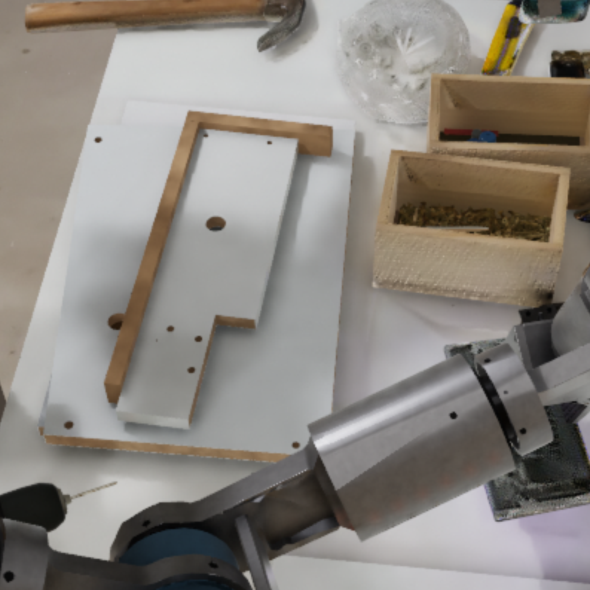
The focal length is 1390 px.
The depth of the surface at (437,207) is 4.3 feet.
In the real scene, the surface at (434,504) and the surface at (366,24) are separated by 2.7 feet, point to point.
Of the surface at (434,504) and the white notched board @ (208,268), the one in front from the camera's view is the surface at (434,504).
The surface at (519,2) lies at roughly 5.0 feet from the camera.
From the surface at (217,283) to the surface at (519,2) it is 1.7 feet.
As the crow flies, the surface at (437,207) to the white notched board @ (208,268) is 0.8 feet.
